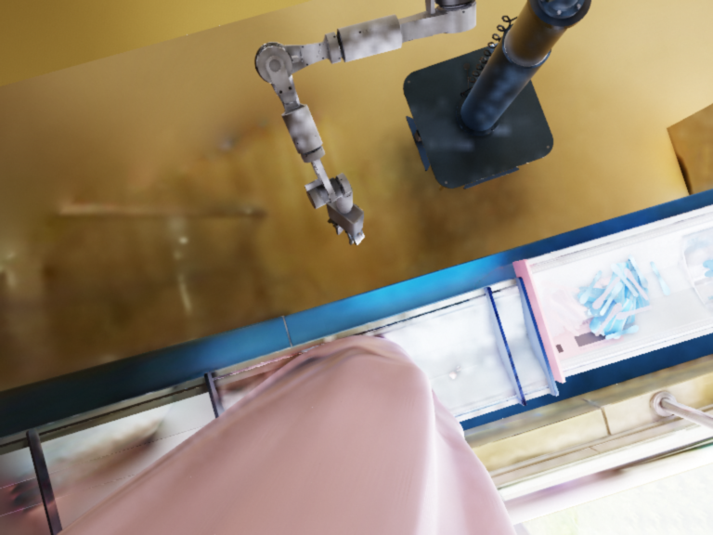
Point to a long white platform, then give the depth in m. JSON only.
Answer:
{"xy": [666, 240], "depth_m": 1.507}

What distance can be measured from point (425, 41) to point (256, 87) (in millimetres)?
835

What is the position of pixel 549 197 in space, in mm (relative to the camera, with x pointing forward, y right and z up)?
(2268, 904, 329)

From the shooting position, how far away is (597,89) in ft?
7.558

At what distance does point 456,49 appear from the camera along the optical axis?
2307mm

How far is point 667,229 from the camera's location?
4.929 feet

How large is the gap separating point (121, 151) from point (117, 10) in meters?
0.684

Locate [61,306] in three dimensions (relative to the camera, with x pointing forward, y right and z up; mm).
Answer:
(2208, -1347, -176)

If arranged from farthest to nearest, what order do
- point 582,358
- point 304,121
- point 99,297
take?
point 99,297, point 582,358, point 304,121

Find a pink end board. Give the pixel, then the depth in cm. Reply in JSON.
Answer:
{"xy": [529, 281], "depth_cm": 146.7}

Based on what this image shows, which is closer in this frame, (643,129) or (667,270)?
(667,270)

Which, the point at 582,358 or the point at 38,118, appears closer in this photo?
the point at 582,358

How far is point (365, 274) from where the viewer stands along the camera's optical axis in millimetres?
2234

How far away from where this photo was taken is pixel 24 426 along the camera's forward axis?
1571mm

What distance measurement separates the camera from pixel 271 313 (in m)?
2.218

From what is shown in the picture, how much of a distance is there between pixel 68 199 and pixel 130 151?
0.359m

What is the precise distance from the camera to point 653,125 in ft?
7.532

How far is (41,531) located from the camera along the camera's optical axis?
1480 mm

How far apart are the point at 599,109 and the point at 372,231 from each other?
1.229 meters
